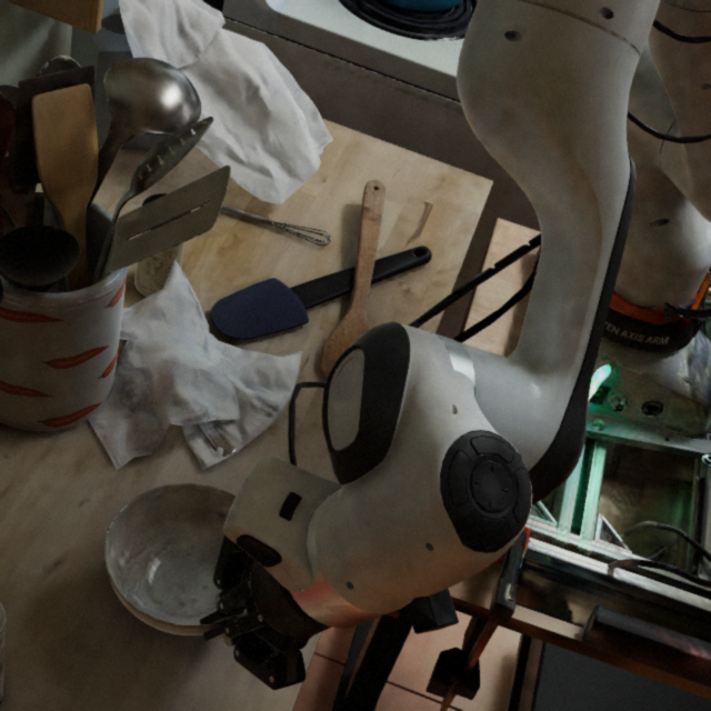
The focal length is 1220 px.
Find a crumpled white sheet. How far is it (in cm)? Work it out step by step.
Position in the image: (160, 372)
Edge pixels: (123, 348), (251, 440)
Span in pixels = sqrt((251 - 123)**2 + (440 - 348)**2) = 158 px
Real span ~ 15.5 cm
Distance from the camera = focal length * real span / span in pixels = 1220 * 15.5 / 158 = 119.7 cm
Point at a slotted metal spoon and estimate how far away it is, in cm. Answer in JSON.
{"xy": [152, 153], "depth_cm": 107.0}
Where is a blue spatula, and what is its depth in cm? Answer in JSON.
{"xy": [280, 311], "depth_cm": 131.4}
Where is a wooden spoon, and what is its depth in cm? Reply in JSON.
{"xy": [338, 340], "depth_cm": 129.4}
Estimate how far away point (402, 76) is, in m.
1.76
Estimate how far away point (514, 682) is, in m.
2.05
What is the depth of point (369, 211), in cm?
143.1
